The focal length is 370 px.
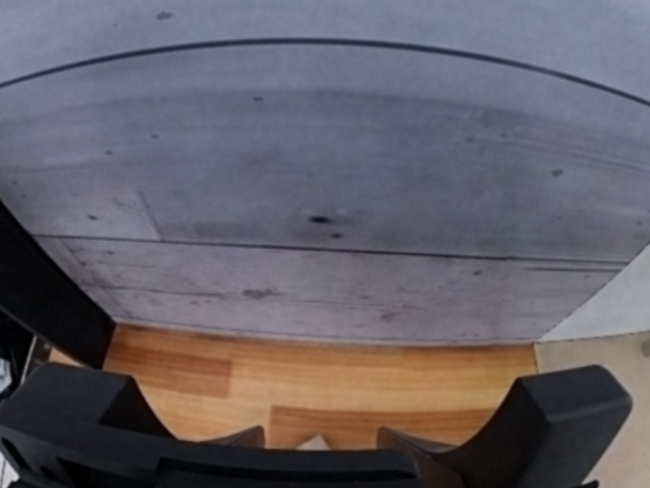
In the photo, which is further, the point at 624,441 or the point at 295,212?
the point at 624,441

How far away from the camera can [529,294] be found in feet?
0.585

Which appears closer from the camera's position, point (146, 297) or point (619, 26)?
point (619, 26)

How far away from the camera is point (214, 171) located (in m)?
0.115

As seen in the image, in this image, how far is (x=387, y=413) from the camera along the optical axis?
0.724 ft

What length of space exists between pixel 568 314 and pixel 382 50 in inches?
8.35

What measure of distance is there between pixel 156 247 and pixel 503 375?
24.0cm

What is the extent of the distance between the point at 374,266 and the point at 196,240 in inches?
3.08

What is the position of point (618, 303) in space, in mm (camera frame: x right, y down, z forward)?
(200, 41, 192)

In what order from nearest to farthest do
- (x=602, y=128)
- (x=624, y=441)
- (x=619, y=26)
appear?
(x=619, y=26) < (x=602, y=128) < (x=624, y=441)

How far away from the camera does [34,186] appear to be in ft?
0.399

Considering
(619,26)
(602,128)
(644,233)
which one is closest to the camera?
(619,26)

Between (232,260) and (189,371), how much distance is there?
0.397 ft

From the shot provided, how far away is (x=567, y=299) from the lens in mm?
184

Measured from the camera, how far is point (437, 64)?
0.264 feet

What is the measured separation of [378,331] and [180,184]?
0.504 ft

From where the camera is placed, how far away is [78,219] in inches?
5.51

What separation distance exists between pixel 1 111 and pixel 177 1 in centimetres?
8.3

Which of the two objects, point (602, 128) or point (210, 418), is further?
point (210, 418)

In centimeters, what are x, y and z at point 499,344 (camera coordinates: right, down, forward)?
(13.0, 7.5, 24.5)

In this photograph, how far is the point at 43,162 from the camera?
110 mm

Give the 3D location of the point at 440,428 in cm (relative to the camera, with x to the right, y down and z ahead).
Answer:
(7.7, 12.3, 21.4)

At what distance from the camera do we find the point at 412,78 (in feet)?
0.278
